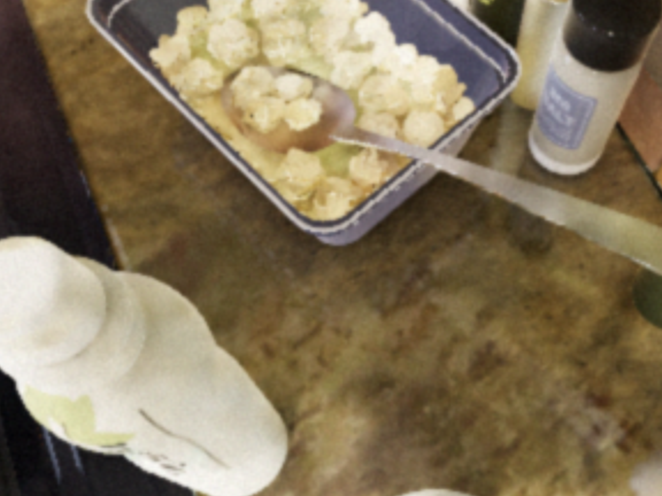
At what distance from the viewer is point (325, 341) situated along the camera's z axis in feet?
1.154

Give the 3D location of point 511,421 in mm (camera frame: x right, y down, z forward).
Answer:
(92, 88, 322)

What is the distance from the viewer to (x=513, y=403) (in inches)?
12.82

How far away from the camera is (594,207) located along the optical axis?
10.42 inches

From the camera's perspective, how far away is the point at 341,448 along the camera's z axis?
1.066 ft

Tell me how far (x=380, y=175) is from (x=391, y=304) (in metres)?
0.068

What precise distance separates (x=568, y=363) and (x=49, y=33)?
1.205 ft

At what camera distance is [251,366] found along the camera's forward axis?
0.350 meters

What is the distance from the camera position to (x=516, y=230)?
14.55 inches

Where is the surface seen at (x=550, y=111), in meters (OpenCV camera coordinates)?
(0.115, -0.069, 0.349)

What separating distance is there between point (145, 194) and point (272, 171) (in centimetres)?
8.2

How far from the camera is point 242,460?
0.260 meters

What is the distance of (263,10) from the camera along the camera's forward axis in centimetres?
39.3

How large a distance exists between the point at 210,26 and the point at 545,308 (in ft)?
0.790

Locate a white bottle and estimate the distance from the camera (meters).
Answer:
(166, 407), 0.184 meters
